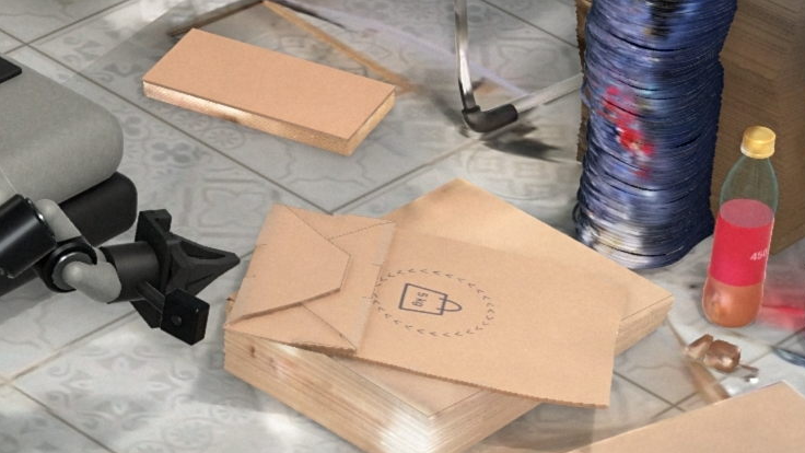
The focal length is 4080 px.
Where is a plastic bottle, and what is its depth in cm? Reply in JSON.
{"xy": [738, 302], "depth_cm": 435.8}
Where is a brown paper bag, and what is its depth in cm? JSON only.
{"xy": [510, 325], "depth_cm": 422.3}
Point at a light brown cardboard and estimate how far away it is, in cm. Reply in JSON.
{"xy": [238, 68], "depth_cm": 476.3}
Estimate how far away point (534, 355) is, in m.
4.18
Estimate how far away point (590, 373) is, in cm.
415.9
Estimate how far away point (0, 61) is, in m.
4.37
